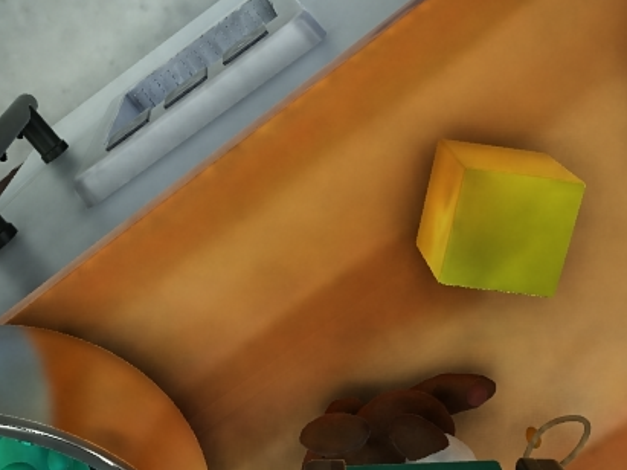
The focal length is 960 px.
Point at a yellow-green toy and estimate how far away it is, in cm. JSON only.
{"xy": [498, 240], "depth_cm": 22.7}
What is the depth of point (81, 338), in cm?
26.5
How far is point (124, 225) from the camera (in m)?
0.260
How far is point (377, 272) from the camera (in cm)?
26.1
